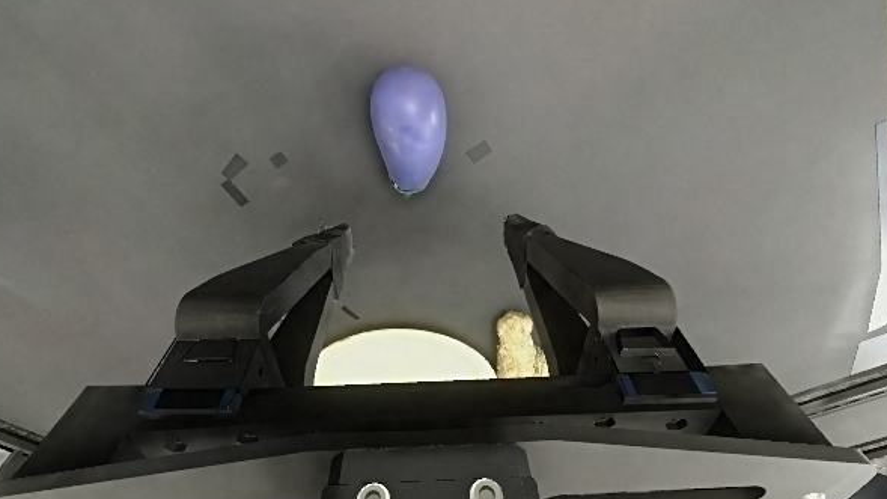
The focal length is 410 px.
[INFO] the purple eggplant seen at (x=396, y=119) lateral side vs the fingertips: left
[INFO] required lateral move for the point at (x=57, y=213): left
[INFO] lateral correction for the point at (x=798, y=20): right
